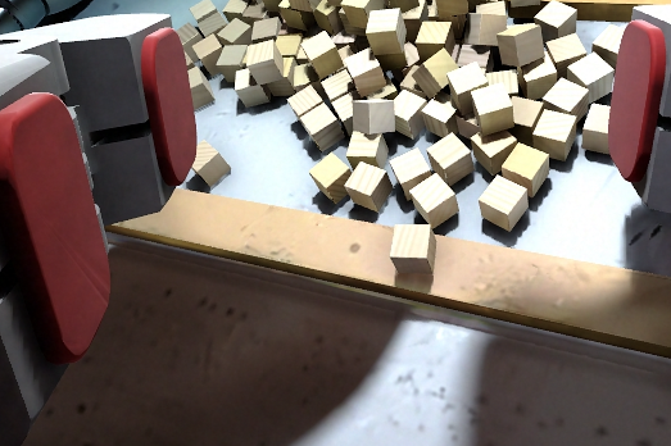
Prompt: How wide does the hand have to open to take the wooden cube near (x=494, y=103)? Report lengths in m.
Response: 0.011 m

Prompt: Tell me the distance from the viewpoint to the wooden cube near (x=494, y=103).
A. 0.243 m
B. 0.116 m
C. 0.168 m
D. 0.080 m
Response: C

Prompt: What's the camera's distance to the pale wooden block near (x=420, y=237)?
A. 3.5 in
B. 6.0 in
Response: B

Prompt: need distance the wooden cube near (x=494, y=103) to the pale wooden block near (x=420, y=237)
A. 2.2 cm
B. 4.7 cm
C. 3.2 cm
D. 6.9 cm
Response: B

